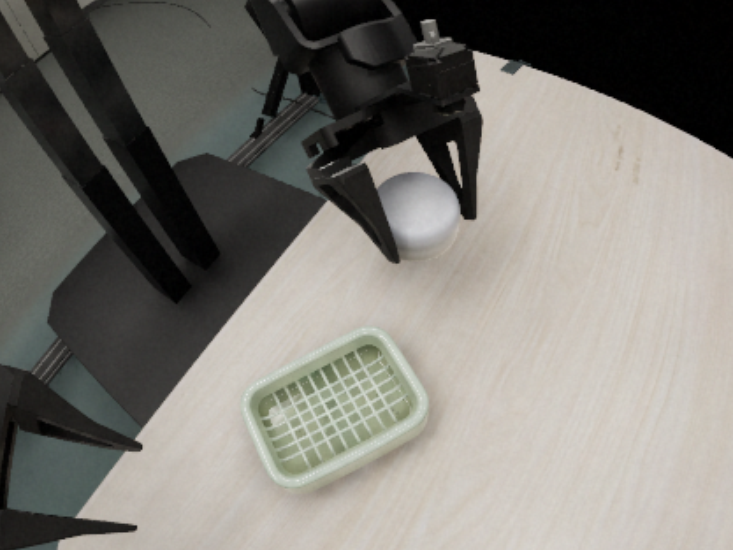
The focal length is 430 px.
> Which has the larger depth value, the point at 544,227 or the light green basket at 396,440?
point at 544,227
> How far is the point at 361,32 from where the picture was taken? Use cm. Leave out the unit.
23.0
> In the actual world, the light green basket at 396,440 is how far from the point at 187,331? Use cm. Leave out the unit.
62.2
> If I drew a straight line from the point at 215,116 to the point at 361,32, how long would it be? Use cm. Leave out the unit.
154.9
